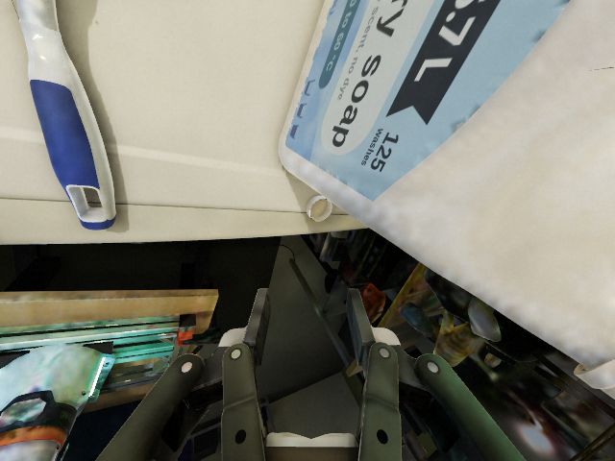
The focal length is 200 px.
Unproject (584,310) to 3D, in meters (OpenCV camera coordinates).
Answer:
(0.105, 0.030, 0.077)

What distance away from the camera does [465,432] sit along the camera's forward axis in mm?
68

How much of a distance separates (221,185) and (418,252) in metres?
0.183

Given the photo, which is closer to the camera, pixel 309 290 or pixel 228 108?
pixel 228 108

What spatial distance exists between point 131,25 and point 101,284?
1609mm

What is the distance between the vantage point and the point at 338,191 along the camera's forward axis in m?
0.129

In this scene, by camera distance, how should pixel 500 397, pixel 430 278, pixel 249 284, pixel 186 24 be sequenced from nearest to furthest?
pixel 186 24, pixel 430 278, pixel 500 397, pixel 249 284

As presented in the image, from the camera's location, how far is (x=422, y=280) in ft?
2.564

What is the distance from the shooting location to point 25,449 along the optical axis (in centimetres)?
31.4

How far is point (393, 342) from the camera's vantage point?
9.9 centimetres

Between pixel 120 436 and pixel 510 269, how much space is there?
0.153 metres

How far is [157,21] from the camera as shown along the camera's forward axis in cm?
13.2

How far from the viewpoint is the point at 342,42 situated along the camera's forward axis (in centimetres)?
12.9

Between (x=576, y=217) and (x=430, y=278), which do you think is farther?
(x=430, y=278)

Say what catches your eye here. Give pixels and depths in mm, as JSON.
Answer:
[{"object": "small whitish ring", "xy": [314, 210], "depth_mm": 270}]

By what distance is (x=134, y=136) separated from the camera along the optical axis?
0.157m

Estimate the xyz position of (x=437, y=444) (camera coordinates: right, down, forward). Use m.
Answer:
(0.052, 0.086, 0.081)

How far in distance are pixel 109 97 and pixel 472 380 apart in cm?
168.0
